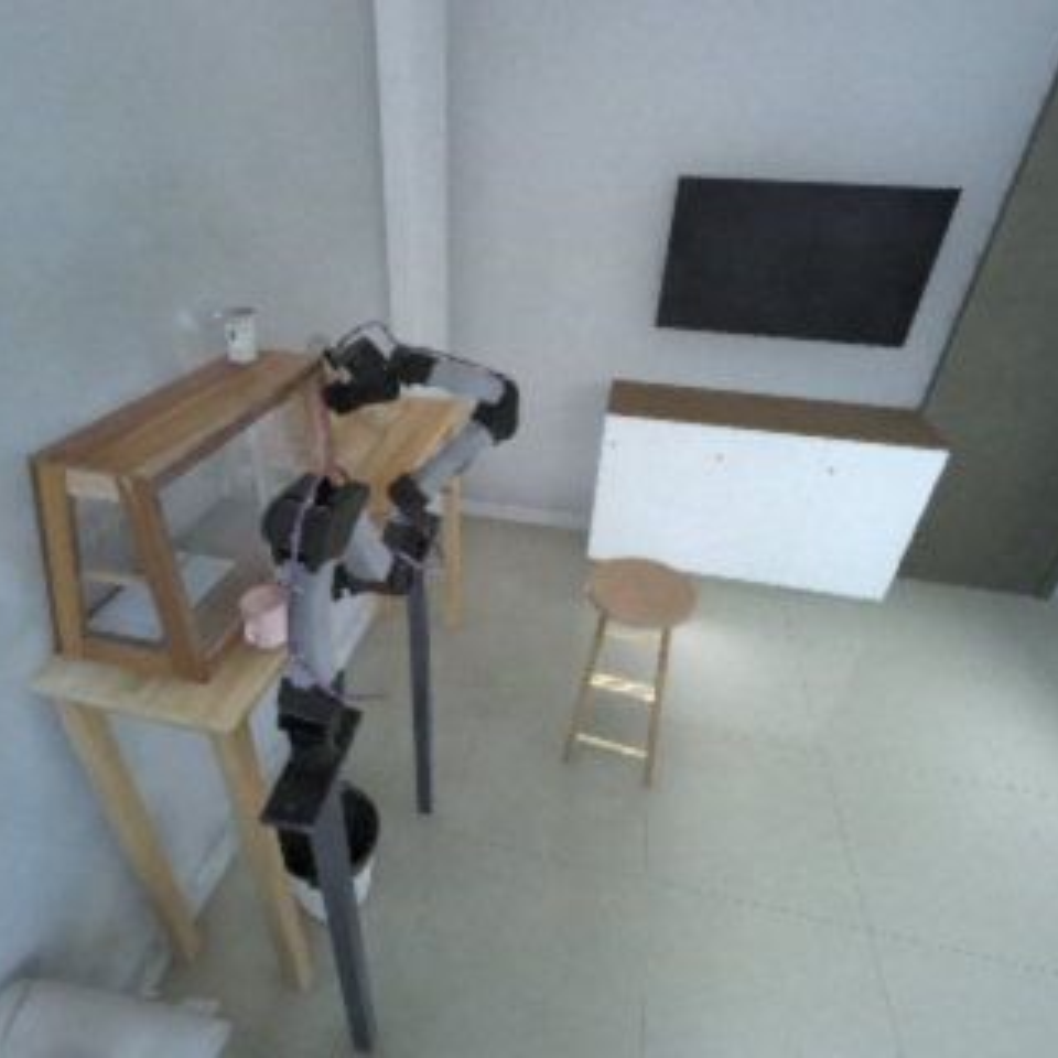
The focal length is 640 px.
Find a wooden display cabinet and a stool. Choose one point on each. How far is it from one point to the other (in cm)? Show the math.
Wooden display cabinet: at (104, 573), depth ≈ 102.9 cm
Stool: at (656, 593), depth ≈ 188.5 cm
Gap across the image ≈ 111.4 cm
Depth gap = 188.5 − 102.9 = 85.6 cm
Distance = √(gap across the image² + depth gap²) = √(111.4² + 85.6²) = 140.5 cm
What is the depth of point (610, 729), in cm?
231.5
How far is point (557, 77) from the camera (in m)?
2.445
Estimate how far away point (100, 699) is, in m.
1.079
